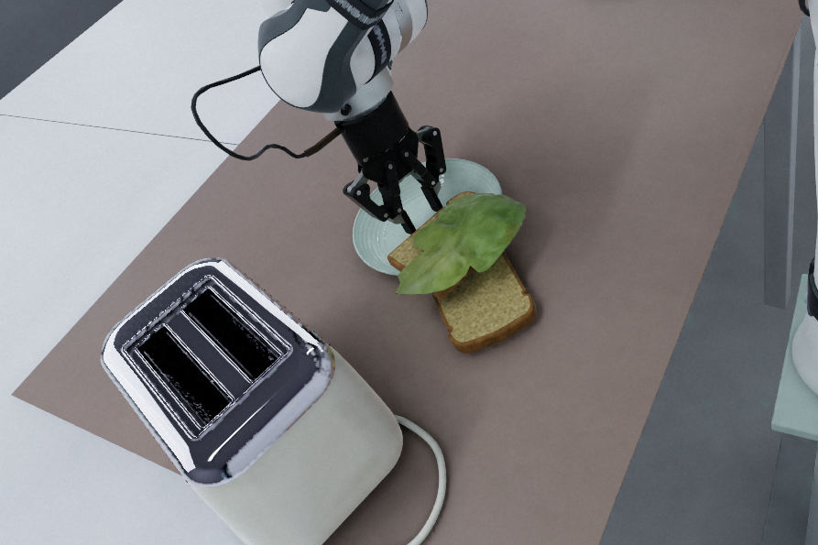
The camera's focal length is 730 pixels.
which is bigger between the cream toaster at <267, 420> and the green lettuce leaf The cream toaster.
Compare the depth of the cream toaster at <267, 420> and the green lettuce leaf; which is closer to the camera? The cream toaster.
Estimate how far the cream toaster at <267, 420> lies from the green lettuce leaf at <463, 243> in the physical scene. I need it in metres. Around 0.316 m.
